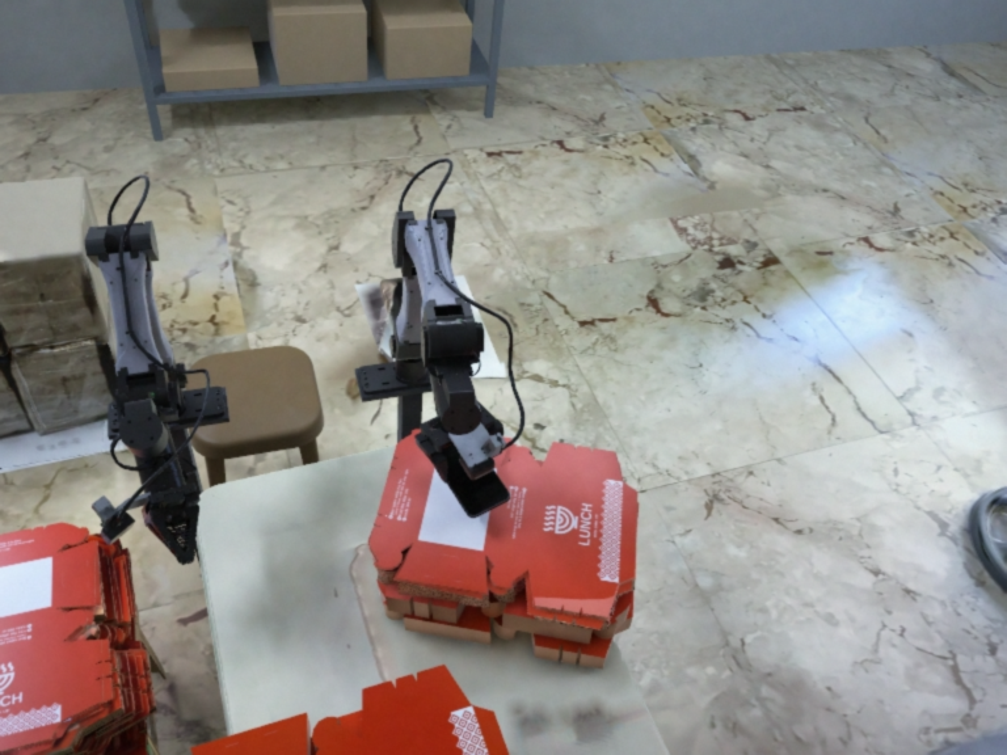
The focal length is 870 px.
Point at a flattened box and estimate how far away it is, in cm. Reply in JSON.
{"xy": [580, 509], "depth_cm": 141.5}
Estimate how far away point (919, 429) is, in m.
2.802
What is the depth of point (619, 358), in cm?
290.0
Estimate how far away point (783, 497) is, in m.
2.555
